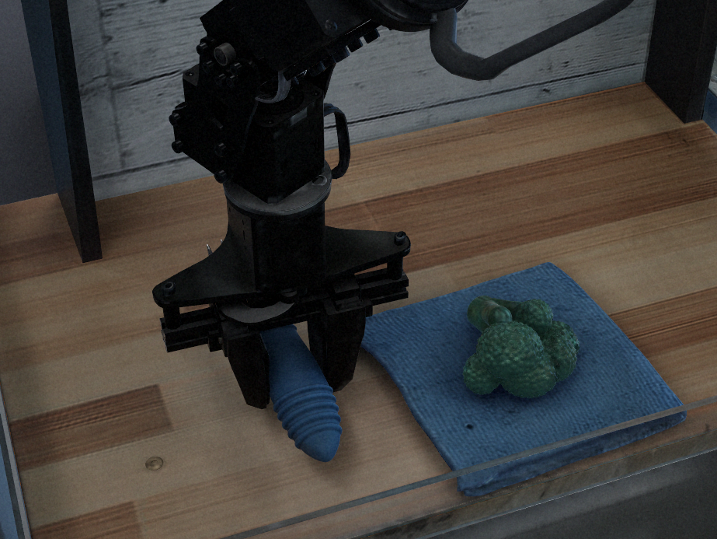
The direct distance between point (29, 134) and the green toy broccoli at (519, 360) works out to 122.2 centimeters.
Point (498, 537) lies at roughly 58.6 centimeters from the camera.
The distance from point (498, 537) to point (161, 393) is 16.4 centimeters.
